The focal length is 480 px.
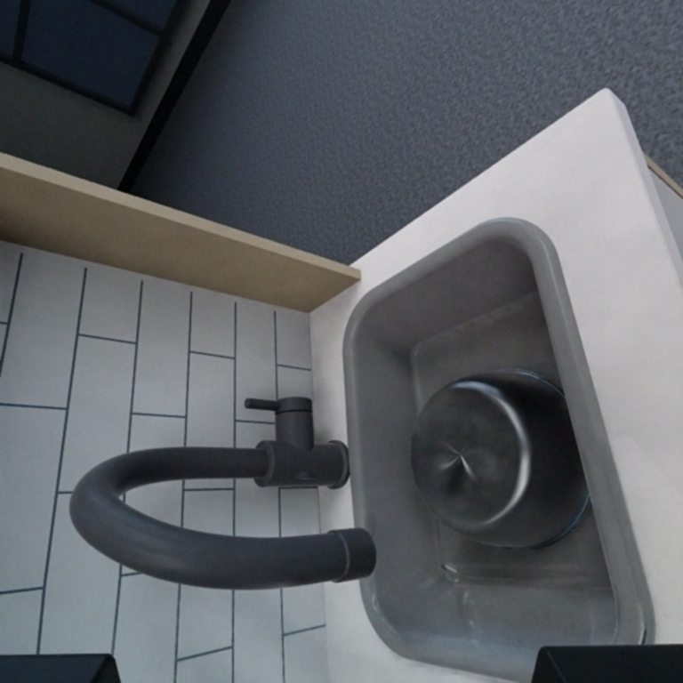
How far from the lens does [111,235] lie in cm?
30.7

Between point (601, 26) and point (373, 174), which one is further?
point (373, 174)

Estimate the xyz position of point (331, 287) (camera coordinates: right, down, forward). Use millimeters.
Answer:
(-8, -45, 398)

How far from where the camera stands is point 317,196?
173.3 cm

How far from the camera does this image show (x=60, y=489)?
0.28 m

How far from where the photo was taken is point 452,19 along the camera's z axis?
4.312 feet

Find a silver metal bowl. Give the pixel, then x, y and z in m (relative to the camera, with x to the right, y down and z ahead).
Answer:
(504, 421), at (0.095, 0.046, 0.279)

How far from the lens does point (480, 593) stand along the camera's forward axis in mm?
314

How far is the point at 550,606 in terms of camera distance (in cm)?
26.9

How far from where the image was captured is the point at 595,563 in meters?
0.28

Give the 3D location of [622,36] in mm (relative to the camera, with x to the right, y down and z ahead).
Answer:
(537, -583, 920)

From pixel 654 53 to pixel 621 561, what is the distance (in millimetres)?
1006

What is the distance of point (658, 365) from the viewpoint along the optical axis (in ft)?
0.69

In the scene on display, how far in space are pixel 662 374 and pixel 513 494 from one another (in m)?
0.10

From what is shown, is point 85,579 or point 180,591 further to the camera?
point 180,591

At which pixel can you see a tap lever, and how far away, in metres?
(261, 405), 0.347 metres

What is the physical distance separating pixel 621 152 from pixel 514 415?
0.15 m

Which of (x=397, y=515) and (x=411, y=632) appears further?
(x=397, y=515)

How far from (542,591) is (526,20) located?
1.25 metres
